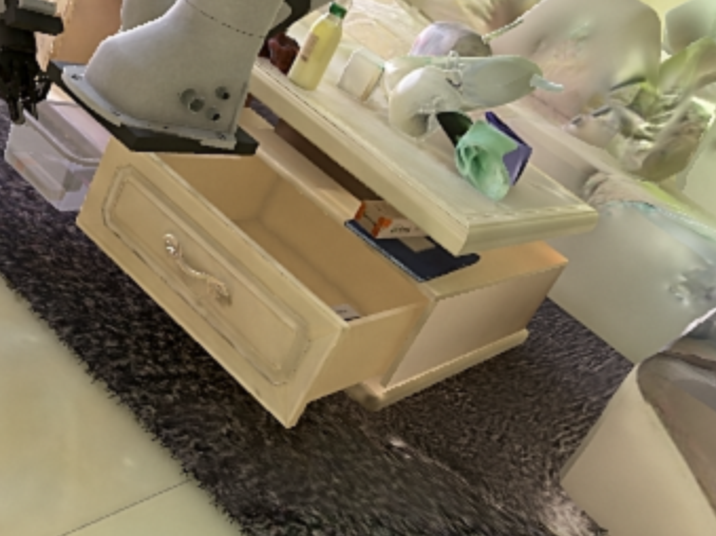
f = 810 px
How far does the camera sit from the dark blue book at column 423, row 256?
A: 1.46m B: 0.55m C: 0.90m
A
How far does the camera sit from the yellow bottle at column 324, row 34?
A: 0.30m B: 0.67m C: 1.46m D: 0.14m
C
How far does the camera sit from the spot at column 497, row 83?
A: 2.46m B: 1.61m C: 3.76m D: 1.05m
B
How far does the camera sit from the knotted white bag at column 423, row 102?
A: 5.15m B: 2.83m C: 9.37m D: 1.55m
D
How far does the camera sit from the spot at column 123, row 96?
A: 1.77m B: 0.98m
B
